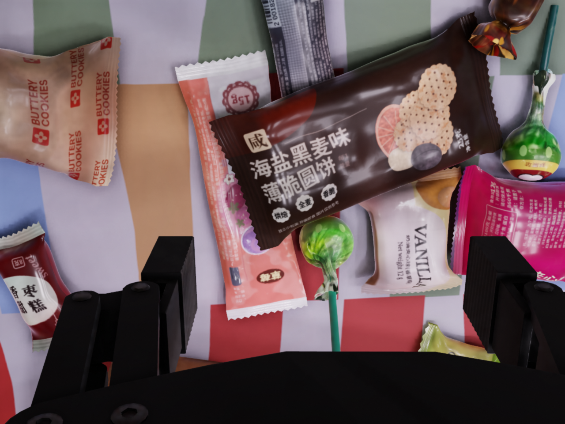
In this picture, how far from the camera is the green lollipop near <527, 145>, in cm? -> 28.9 cm.
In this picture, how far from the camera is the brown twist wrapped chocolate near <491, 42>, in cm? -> 27.7 cm.
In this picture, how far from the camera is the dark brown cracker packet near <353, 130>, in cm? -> 27.3 cm.
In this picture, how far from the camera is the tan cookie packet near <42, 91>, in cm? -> 24.8 cm.
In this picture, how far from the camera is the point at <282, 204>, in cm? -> 27.3 cm.
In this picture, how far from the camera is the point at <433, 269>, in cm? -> 29.9 cm.
